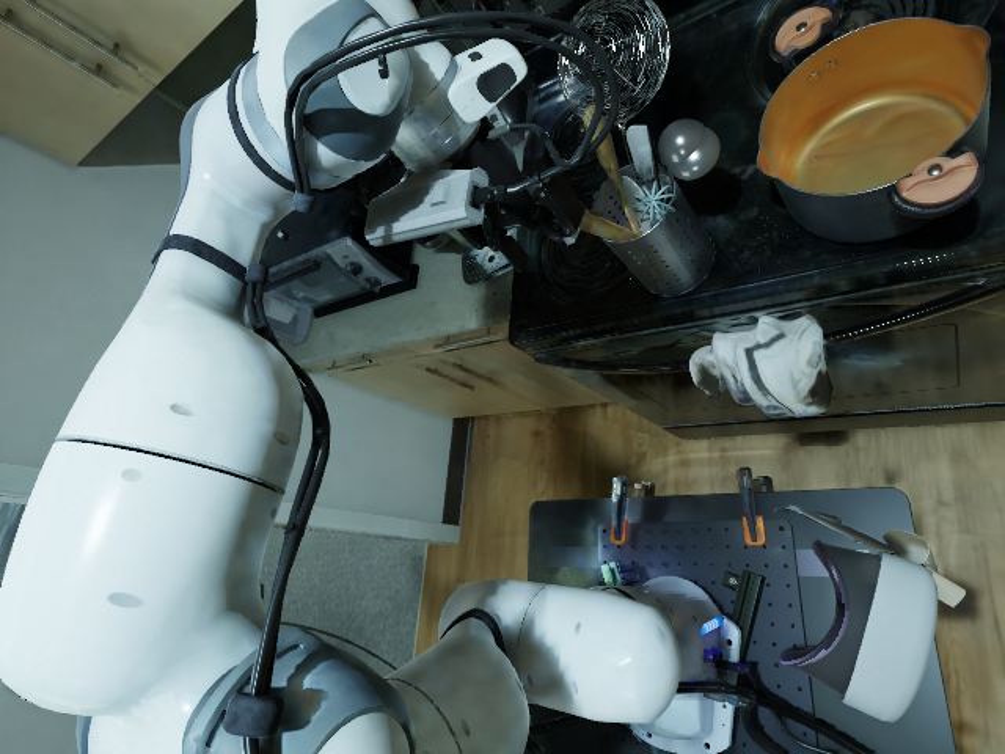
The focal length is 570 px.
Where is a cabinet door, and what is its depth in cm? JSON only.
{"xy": [391, 377], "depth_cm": 175.3}
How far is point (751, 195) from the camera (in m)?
0.859
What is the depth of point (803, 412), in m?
0.838
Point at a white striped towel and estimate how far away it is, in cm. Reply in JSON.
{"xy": [784, 369], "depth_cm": 80.7}
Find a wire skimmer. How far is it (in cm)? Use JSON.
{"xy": [580, 18], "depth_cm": 72.5}
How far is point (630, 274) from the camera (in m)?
0.948
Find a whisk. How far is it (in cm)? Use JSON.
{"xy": [649, 200], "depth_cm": 69.2}
